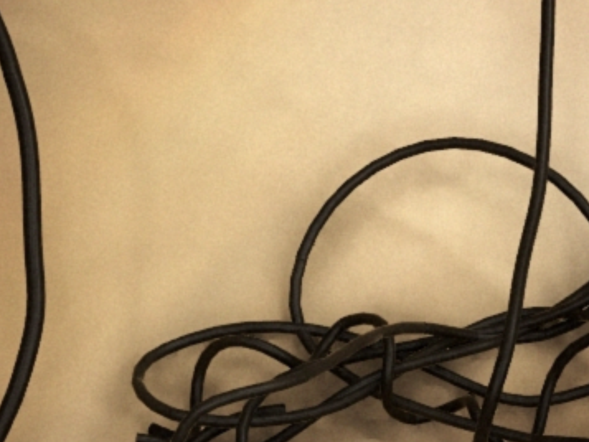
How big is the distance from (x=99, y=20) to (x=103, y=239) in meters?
0.06

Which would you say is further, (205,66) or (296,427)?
(205,66)

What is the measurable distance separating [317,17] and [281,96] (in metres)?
0.02

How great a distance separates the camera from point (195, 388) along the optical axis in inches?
26.08

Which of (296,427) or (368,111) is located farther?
(368,111)

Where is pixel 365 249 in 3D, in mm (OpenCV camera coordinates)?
(16, 7, 684)

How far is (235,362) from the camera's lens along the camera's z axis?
2.199ft

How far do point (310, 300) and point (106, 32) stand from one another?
0.270 ft

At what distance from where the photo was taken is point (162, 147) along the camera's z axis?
69.1 centimetres

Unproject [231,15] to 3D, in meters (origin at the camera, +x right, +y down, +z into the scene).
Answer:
(-0.015, -0.048, 0.707)

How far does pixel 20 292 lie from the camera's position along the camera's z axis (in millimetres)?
673

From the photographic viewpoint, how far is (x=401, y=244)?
685mm

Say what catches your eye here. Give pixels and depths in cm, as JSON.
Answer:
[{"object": "coiled black cable", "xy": [424, 355], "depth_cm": 66.5}, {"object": "black speaker cable", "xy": [533, 215], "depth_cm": 62.8}]

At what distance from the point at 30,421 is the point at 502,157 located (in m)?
0.13

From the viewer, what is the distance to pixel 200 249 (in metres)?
0.68

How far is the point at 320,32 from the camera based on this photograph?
707mm

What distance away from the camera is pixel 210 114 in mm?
696
